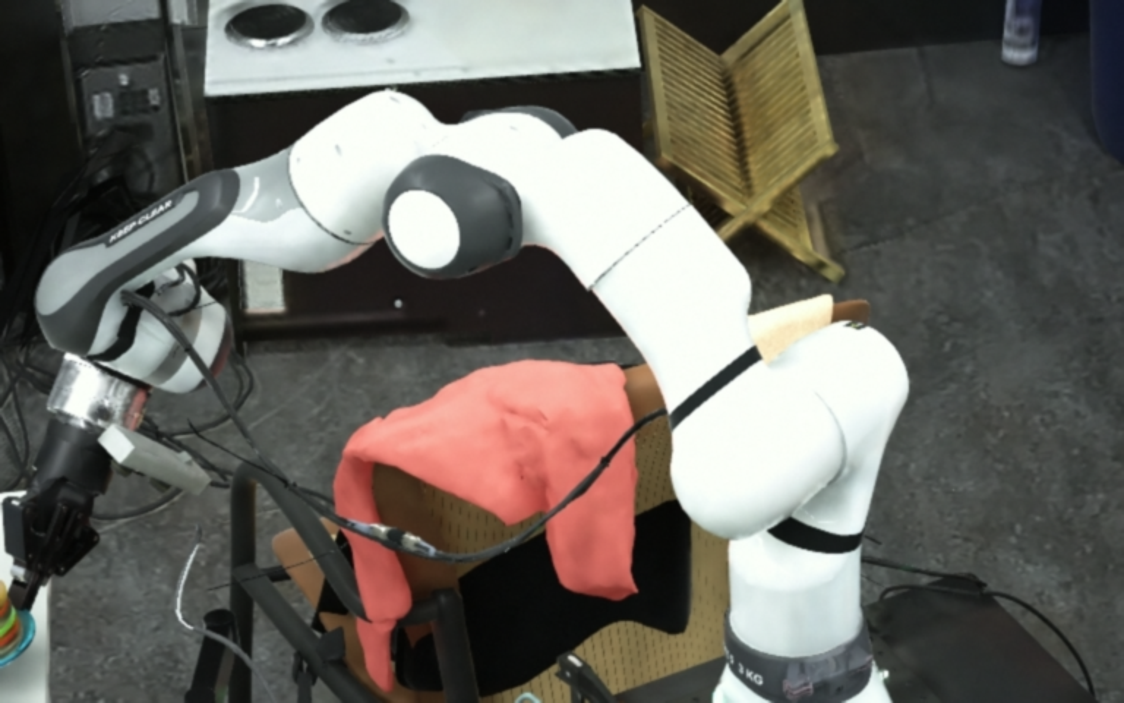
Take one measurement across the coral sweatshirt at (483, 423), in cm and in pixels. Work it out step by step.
Real size ≈ 13.3 cm
Edge pixels: (483, 367), (483, 508)
Size in the image = 508 - 367 = 141 px
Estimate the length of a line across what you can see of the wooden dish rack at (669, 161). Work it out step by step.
Real size ≈ 25.6 cm
Edge pixels: (655, 149), (832, 138)
Size in the image = √((832 - 655)² + (149 - 138)²) = 177 px
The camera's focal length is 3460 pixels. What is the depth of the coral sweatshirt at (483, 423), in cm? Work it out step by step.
Distance = focal length × real size / size in the image = 3460 × 13.3 / 141 = 326.4 cm
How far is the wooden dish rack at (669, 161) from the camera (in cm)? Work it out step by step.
Distance = focal length × real size / size in the image = 3460 × 25.6 / 177 = 500.4 cm
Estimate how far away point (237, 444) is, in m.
4.837
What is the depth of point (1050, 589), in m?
4.485
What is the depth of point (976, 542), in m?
4.575
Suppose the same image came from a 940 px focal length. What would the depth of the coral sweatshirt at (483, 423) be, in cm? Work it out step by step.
Distance = focal length × real size / size in the image = 940 × 13.3 / 141 = 88.7 cm
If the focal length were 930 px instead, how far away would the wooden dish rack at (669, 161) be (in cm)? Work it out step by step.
Distance = focal length × real size / size in the image = 930 × 25.6 / 177 = 134.5 cm
